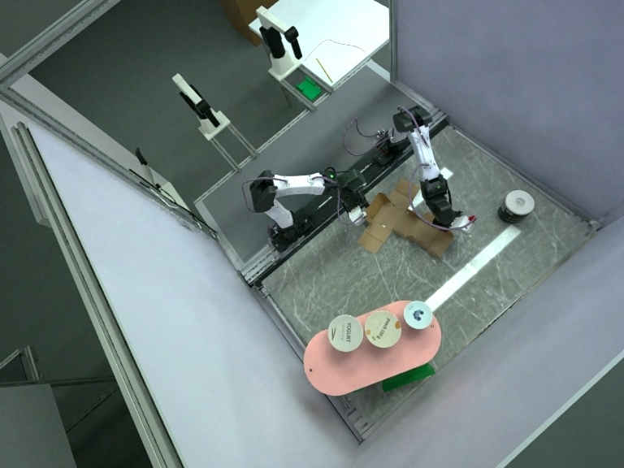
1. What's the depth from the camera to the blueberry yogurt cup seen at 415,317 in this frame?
From the look of it, the blueberry yogurt cup seen at 415,317 is 84.8cm from the camera.
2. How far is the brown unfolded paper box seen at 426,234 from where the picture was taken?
The brown unfolded paper box seen at 426,234 lies at roughly 133.6cm from the camera.
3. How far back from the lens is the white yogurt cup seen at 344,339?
Relative to the camera, the white yogurt cup seen at 344,339 sits at a depth of 86.6cm.
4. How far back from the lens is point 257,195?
The distance from the camera to point 257,195 is 109.5cm.
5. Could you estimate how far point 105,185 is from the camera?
Relative to the camera, point 105,185 sits at a depth of 91.3cm.
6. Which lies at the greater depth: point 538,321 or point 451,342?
Of the two, point 538,321 and point 451,342, the farther is point 451,342.
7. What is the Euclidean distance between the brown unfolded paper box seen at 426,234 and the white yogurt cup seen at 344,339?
A string stretched from the brown unfolded paper box seen at 426,234 to the white yogurt cup seen at 344,339 would measure 67.2cm.
